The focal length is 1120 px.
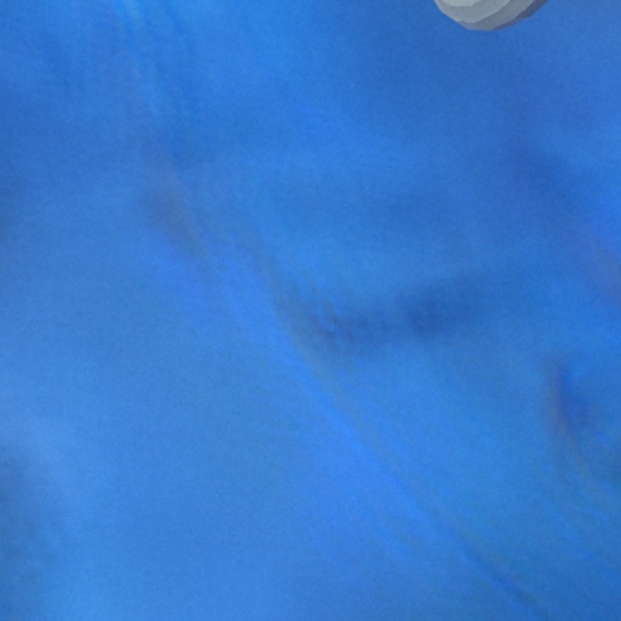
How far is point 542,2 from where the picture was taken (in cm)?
9.1

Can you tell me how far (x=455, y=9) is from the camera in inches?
4.02

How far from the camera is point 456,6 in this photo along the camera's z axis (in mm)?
101

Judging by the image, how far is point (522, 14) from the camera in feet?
0.305

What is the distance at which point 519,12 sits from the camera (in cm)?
9.3
